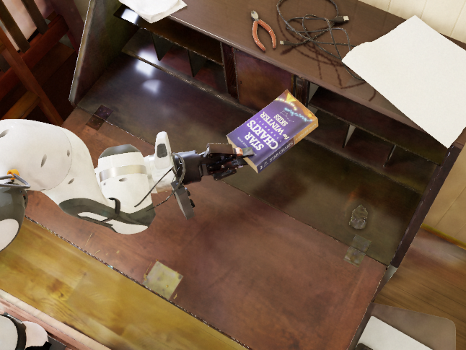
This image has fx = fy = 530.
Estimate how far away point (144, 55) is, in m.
1.572
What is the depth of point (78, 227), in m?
1.363
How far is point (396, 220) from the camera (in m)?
1.347
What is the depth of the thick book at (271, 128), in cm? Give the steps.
Physical size ≈ 11.6 cm
Endpoints: (258, 112), (288, 149)
Size in the image = sqrt((288 - 258)^2 + (149 - 112)^2) = 48 px
Depth = focal length * physical size / size in the image = 530 * 11.6 / 48 = 128.1 cm
